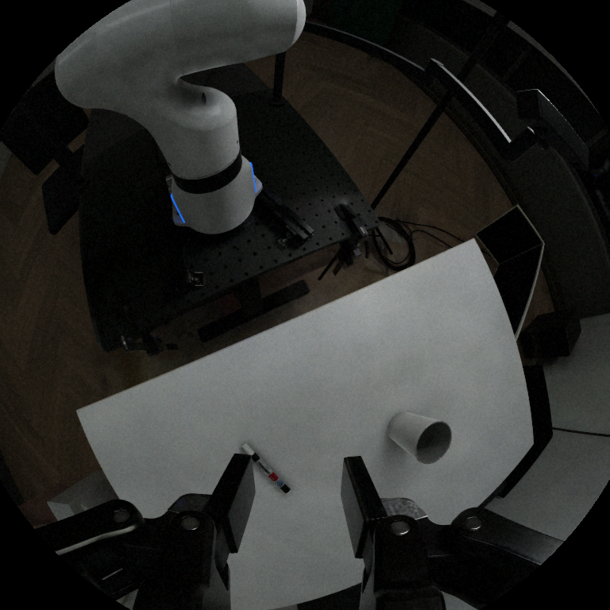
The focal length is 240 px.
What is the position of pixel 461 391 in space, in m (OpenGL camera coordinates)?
(0.394, -0.217, -0.496)

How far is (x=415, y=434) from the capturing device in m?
0.352

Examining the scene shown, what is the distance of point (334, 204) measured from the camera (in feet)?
1.609

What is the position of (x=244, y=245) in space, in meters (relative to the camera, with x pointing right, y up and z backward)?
(-0.116, 0.115, -0.445)

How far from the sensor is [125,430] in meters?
0.380

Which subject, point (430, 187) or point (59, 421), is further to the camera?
point (430, 187)

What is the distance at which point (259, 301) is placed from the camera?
3.028ft

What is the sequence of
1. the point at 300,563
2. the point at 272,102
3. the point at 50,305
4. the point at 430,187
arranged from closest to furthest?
the point at 300,563 → the point at 272,102 → the point at 50,305 → the point at 430,187

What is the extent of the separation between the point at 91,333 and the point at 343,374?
1448mm

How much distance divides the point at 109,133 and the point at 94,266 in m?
0.527

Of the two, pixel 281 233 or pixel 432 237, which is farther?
pixel 432 237

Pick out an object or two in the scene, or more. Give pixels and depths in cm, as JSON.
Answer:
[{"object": "white mug", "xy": [414, 438], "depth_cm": 34.6}]

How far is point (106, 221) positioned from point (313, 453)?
2.278 feet

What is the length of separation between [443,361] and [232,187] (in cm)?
57.2

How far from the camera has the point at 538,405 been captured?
723 millimetres

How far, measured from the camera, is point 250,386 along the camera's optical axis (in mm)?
442

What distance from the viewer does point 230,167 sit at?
0.956 feet

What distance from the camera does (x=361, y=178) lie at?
1441mm
